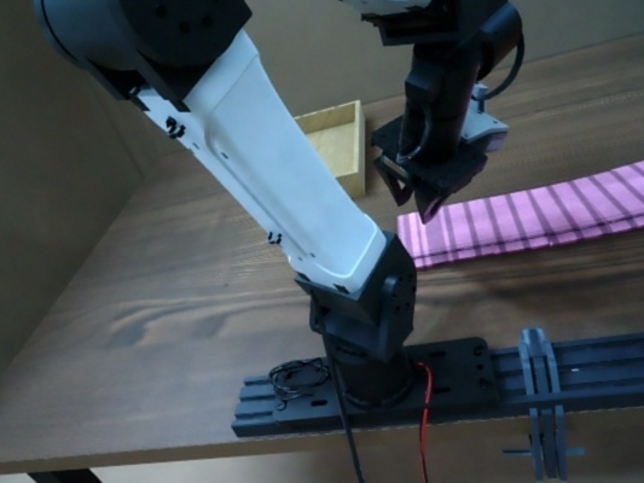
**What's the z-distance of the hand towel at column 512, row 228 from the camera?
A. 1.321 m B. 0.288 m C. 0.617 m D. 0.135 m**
C.

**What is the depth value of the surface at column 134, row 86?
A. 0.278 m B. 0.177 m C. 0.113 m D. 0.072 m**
A.

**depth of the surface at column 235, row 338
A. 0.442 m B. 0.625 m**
B.

